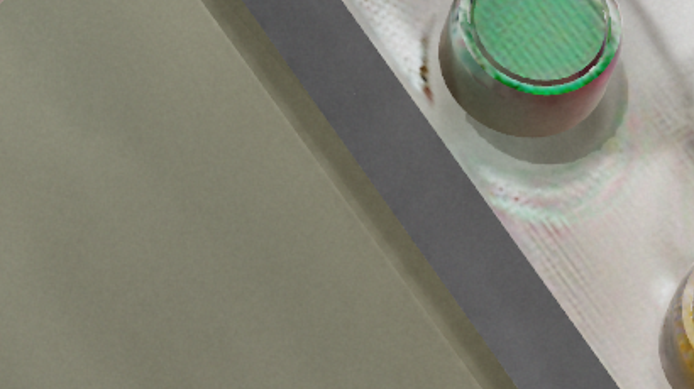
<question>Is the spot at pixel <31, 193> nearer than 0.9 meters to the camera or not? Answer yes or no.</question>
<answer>No</answer>
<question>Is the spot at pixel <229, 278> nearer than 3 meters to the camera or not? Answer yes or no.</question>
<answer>Yes</answer>
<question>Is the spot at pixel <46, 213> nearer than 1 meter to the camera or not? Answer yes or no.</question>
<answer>No</answer>
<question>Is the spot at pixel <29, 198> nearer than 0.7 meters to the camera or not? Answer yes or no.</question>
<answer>No</answer>
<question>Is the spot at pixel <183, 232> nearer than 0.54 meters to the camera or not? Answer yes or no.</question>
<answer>No</answer>
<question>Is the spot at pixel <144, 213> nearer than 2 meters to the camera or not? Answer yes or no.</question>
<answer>Yes</answer>
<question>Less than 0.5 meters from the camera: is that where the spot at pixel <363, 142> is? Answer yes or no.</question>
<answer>No</answer>
